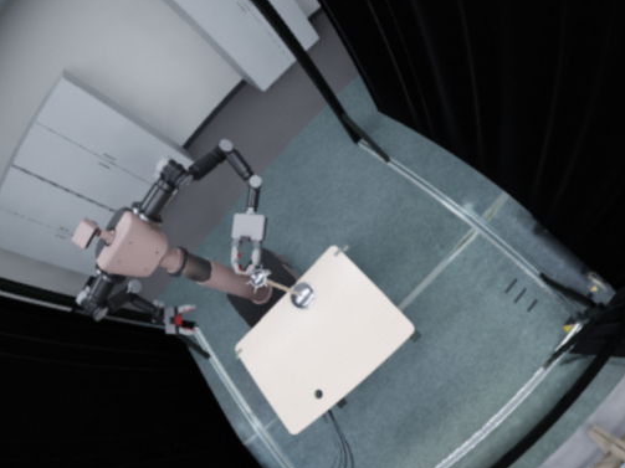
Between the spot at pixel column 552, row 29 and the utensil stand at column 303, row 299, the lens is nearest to the spot at pixel column 552, row 29.
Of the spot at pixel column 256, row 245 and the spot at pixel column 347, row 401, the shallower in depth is the spot at pixel column 256, row 245.
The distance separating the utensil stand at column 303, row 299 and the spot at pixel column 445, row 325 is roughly 3 ft.
